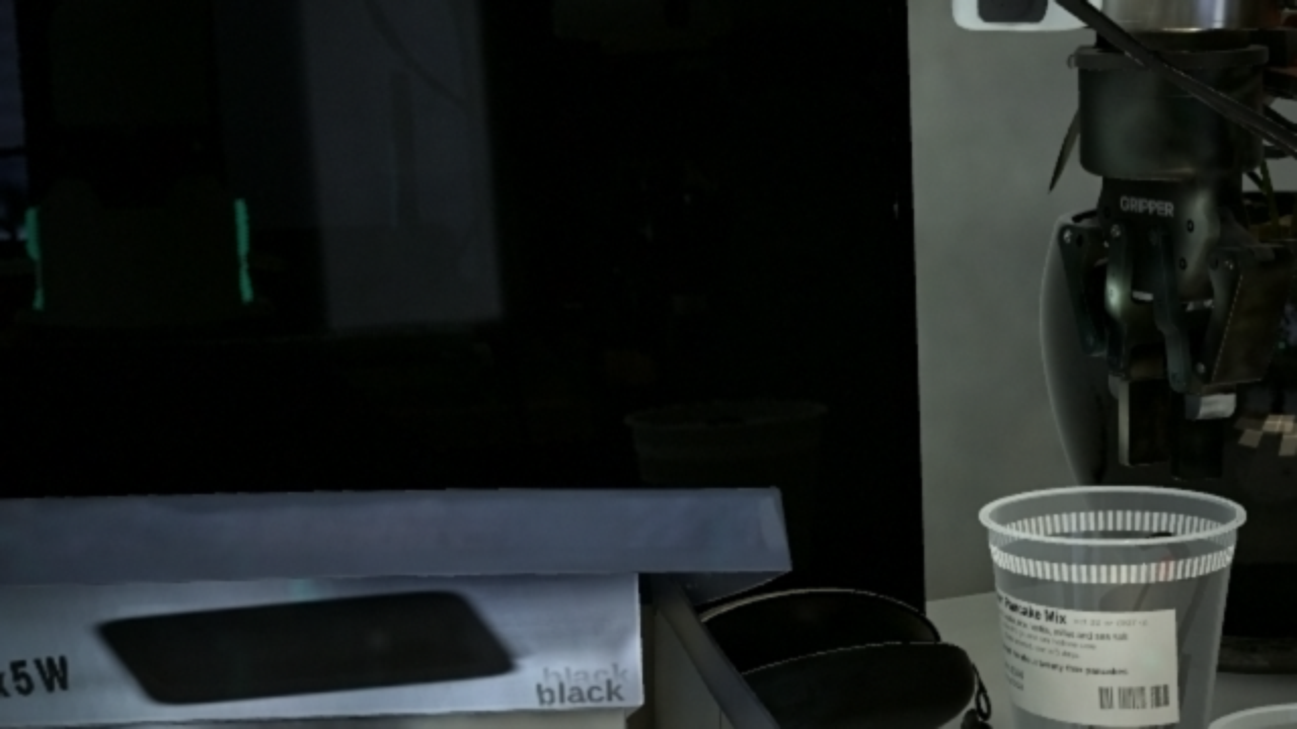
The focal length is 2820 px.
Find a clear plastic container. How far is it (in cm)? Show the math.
Position in the image: (1079, 574)
Edge pixels: (999, 607), (1223, 607)
Size in the image = 1223 − 999 = 224 px
Physical size ≈ 9.6 cm
Depth = focal length × physical size ÷ size in the image = 2820 × 9.6 ÷ 224 = 120.9 cm
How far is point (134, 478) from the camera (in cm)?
125.7
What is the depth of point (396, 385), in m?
1.303
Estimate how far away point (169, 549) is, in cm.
98.4
